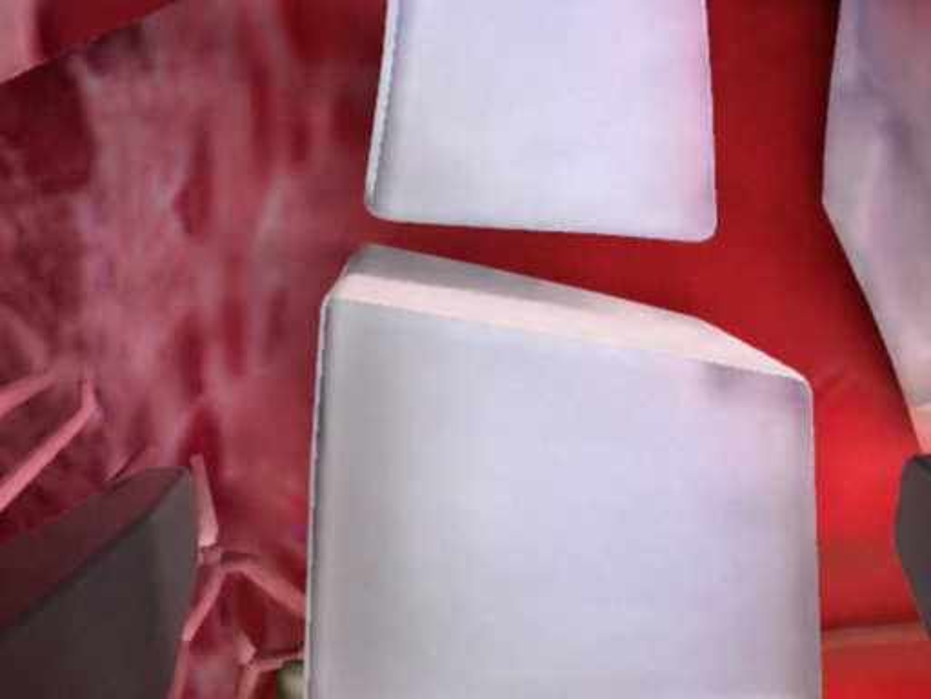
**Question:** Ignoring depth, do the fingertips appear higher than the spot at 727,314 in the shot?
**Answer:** no

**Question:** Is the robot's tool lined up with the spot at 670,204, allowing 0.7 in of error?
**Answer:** no

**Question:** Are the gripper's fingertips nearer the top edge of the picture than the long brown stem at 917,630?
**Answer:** yes

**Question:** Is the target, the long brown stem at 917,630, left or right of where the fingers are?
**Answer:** right

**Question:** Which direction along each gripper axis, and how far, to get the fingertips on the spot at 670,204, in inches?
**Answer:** right by 0.5 in, up by 1.1 in, forward by 0.6 in

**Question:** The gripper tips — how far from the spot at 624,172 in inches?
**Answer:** 1.4 in

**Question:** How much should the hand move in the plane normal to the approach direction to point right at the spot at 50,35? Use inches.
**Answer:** left by 2.2 in, up by 1.7 in

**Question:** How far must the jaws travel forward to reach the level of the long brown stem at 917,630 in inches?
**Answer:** 0.9 in

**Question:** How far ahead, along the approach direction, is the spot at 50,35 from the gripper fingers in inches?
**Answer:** 1.3 in

